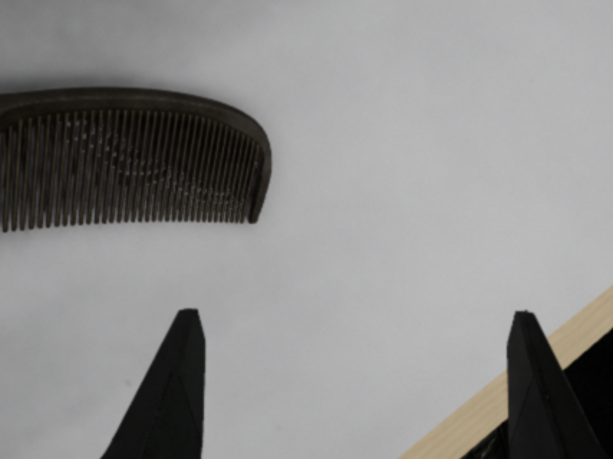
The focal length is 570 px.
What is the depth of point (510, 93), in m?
0.32
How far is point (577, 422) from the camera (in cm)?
8.8
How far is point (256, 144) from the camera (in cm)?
23.4
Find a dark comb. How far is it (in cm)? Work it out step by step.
Pixel: (172, 125)
Endpoints: (83, 86), (86, 223)
Size in pixels = √((86 - 83)² + (223 - 86)²) = 137 px
True size ≈ 4.9 cm
Distance from the camera = focal length · true size / size in pixels = 570 · 4.9 / 137 = 20.4 cm
